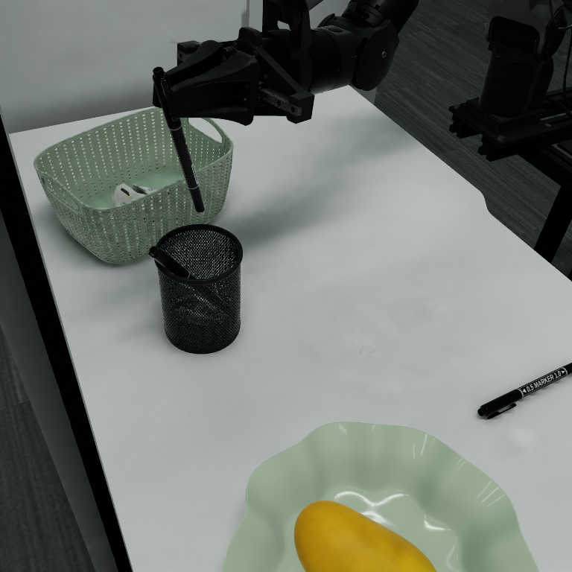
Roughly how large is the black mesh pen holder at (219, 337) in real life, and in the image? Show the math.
Real size ≈ 13.0 cm
Edge pixels: (198, 224), (198, 354)
Size in pixels = 354 − 224 = 130 px
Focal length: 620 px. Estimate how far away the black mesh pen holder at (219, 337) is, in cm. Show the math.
Distance from the camera = focal length × real size ÷ size in pixels = 620 × 13.0 ÷ 130 = 62.0 cm
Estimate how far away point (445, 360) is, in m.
0.639
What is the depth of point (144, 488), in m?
0.520
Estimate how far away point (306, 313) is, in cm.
67.6
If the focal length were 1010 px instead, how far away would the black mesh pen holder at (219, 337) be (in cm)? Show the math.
Distance from the camera = focal length × real size ÷ size in pixels = 1010 × 13.0 ÷ 130 = 101.0 cm
